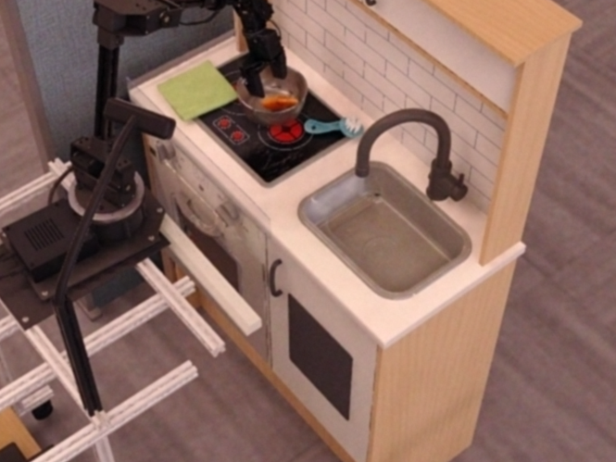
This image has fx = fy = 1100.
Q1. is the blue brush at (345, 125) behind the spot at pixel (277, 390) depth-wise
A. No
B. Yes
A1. A

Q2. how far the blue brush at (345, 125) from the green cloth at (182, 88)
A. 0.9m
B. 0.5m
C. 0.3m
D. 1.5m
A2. C

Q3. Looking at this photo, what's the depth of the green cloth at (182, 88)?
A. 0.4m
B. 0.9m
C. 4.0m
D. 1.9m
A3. D

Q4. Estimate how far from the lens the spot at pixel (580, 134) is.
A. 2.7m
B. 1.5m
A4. A

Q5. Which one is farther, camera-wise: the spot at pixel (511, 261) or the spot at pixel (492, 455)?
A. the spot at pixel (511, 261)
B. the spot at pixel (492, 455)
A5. B

